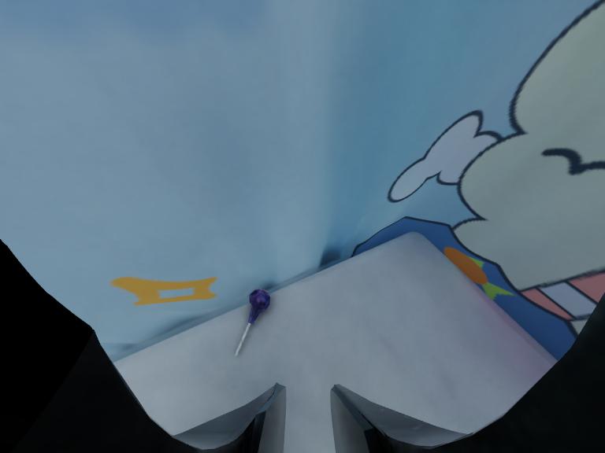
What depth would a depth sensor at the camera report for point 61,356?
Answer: 1.2 cm
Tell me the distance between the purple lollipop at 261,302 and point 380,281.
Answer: 17.3 cm
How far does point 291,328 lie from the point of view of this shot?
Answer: 23.5 cm
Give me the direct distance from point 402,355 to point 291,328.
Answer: 13.6 cm
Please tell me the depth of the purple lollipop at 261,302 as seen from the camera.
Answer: 23.3 cm
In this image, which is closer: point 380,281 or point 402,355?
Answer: point 402,355
